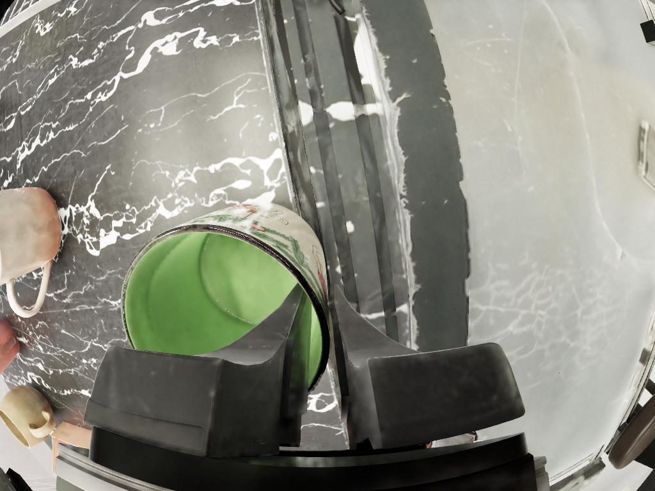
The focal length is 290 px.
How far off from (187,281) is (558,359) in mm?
392

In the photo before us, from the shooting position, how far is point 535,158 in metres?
0.203

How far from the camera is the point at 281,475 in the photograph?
24 mm

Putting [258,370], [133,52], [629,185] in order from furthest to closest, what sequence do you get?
[629,185], [133,52], [258,370]

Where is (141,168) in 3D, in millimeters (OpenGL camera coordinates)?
(-156, 65, -206)

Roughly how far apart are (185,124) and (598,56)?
422 mm

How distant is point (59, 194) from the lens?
210 millimetres

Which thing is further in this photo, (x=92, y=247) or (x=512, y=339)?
(x=512, y=339)

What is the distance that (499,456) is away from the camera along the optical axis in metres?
0.023

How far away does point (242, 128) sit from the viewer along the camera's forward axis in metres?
0.201

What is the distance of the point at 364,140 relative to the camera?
20.7 centimetres

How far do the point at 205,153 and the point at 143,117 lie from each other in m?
0.070

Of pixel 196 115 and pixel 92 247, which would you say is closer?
pixel 196 115

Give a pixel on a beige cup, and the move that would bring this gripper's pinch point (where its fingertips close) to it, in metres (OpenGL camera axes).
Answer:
[43, 415], offset (-0.452, -0.258, -0.110)

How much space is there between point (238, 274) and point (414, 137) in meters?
0.167

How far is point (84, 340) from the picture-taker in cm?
24.9

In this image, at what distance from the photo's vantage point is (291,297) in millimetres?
119

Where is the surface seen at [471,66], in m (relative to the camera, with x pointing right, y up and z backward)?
(0.116, 0.144, -0.187)

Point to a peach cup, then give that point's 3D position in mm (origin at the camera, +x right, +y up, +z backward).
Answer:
[36, 229], at (-269, 15, -176)
